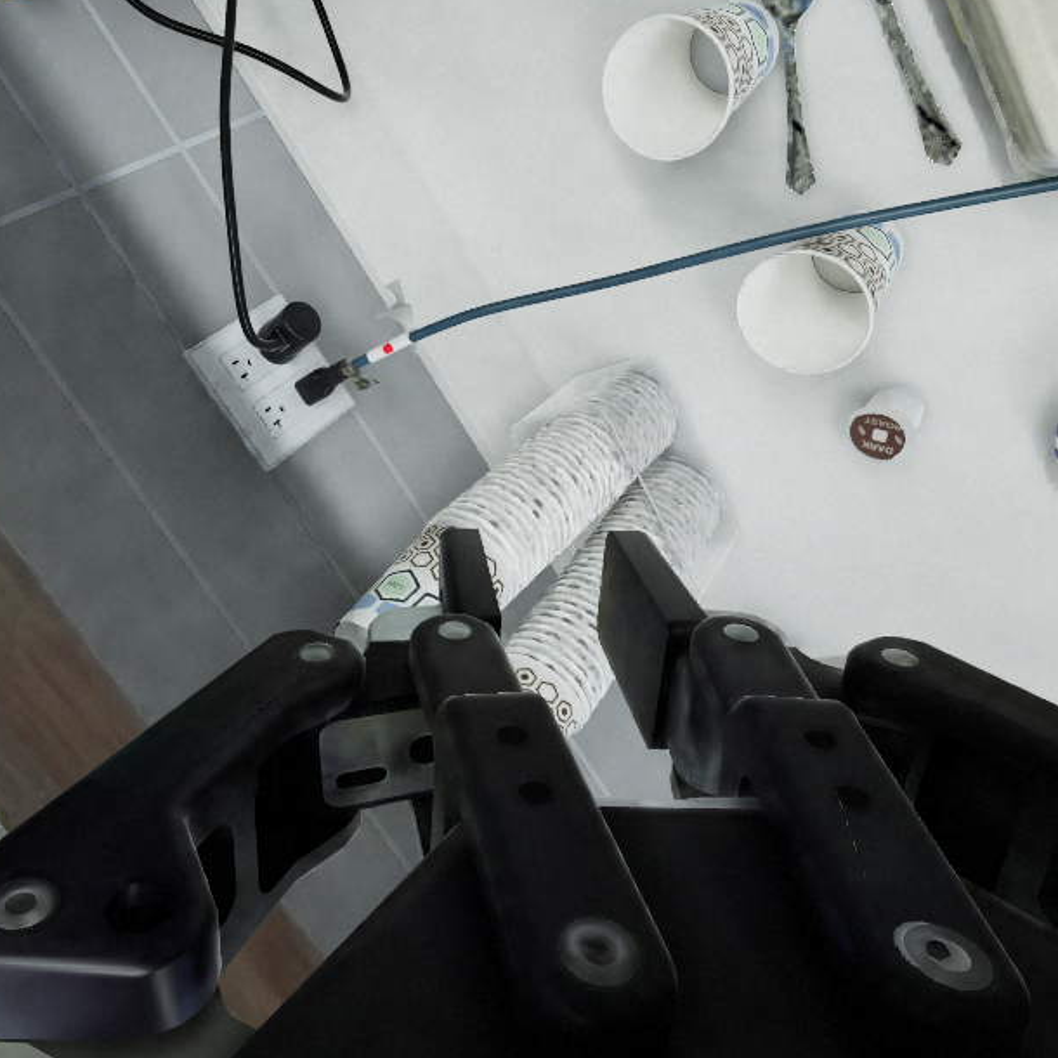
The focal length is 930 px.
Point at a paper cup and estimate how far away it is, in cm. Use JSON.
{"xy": [732, 47], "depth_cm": 57.5}
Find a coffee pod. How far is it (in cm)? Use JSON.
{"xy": [885, 436], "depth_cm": 69.9}
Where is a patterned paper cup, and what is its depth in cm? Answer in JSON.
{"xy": [835, 274], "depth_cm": 69.5}
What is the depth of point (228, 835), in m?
0.10
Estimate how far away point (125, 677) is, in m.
0.66
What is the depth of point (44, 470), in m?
0.66
